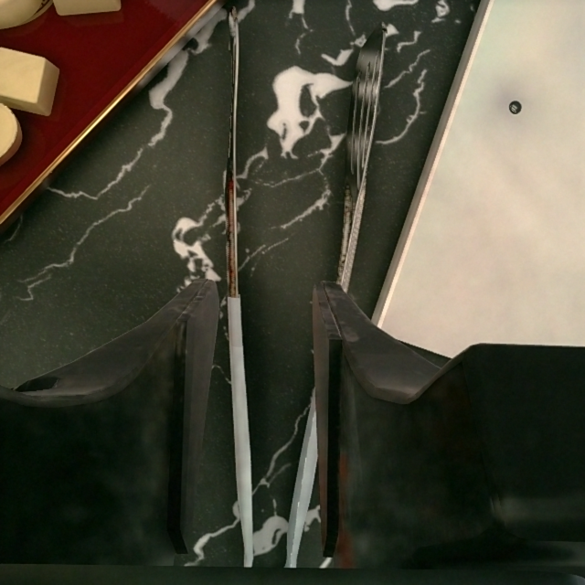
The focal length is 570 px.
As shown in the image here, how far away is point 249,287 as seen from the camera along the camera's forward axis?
254mm

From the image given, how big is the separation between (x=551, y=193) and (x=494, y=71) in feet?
0.189

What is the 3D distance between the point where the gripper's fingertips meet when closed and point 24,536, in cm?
9.8

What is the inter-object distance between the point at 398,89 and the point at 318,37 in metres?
0.042

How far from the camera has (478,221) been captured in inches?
9.56

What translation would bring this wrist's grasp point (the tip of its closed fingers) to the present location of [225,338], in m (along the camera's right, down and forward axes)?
(-0.024, 0.026, 0.110)

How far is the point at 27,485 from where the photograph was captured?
5.1 centimetres

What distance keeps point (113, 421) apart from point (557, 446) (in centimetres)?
5.8

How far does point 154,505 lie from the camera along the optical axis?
99 millimetres

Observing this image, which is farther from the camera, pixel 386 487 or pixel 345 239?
pixel 345 239

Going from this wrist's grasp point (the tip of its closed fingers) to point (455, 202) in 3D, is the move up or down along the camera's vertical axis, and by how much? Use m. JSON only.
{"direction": "up", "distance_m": 0.033}

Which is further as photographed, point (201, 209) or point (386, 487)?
point (201, 209)

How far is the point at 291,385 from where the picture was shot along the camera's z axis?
25.6cm

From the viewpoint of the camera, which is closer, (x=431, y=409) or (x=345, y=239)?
(x=431, y=409)

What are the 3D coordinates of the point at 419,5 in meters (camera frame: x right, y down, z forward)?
(0.057, -0.130, 0.257)

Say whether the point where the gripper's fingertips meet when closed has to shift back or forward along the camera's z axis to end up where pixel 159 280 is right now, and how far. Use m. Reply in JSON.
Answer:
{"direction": "forward", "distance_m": 0.107}

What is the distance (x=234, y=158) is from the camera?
0.215 meters

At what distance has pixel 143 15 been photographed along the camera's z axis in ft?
0.800

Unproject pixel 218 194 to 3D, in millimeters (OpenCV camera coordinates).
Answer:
(-33, -43, 252)

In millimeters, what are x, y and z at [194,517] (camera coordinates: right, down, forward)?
(-44, 101, 254)

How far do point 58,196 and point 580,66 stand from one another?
0.233m

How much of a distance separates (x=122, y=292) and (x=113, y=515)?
18.2 cm

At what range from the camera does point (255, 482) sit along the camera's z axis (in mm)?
256

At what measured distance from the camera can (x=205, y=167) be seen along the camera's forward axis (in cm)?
25.1

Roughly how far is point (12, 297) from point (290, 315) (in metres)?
0.120
